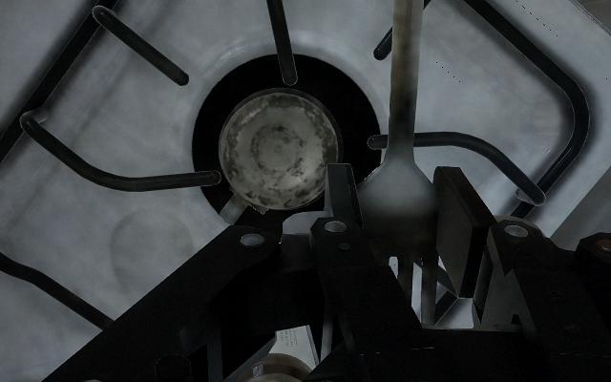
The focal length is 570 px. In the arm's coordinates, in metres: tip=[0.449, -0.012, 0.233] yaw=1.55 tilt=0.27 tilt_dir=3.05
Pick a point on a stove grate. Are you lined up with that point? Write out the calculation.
Stove grate: at (73, 160)
Spot straight below the gripper: (338, 148)
Error right in the picture ≈ -0.121 m
Error up in the picture ≈ -0.003 m
Picture right, in the arm's axes = (cos(yaw), sin(yaw)) = (cos(1.55), sin(1.55)) = (0.021, 1.000)
Picture up, in the arm's axes = (-sin(yaw), cos(yaw)) = (-1.000, 0.021)
Move = error right × picture right + error up × picture up = -0.121 × (0.021, 1.000) + (-0.003) × (-1.000, 0.021) = (0.000, -0.121) m
Goal = tip + move = (0.449, -0.012) + (0.000, -0.121) = (0.449, -0.133) m
Length of the move = √(0.000² + (-0.121)²) = 0.121 m
Lined up (within 0.02 m)? 0.121 ≥ 0.02, so no
